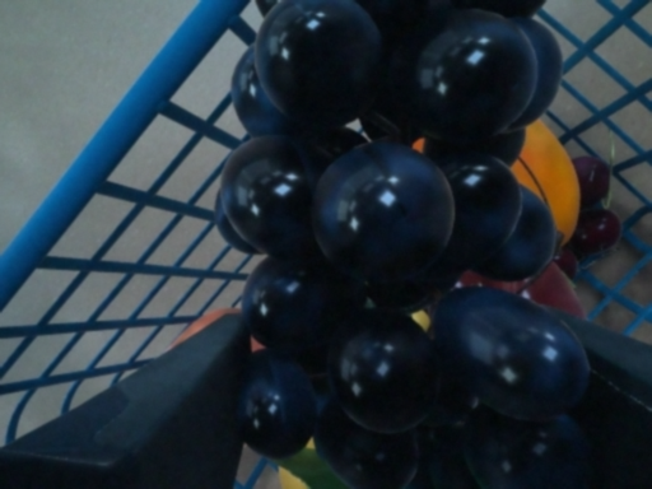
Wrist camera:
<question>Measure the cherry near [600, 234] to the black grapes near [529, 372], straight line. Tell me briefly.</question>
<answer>Best guess: 0.25 m.</answer>
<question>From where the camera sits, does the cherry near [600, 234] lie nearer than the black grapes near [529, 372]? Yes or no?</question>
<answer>No.</answer>
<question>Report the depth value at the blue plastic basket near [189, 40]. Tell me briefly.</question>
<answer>Its depth is about 0.15 m.</answer>
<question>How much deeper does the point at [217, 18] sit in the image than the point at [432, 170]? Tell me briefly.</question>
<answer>About 0.09 m.</answer>
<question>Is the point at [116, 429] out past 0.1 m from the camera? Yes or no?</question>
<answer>No.</answer>
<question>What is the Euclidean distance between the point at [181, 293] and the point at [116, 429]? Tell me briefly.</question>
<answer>0.29 m</answer>
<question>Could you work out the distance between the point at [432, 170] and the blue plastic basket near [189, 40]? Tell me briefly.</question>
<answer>It comes to 0.11 m.</answer>
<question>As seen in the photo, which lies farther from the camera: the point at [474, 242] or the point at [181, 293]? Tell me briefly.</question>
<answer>The point at [181, 293].</answer>
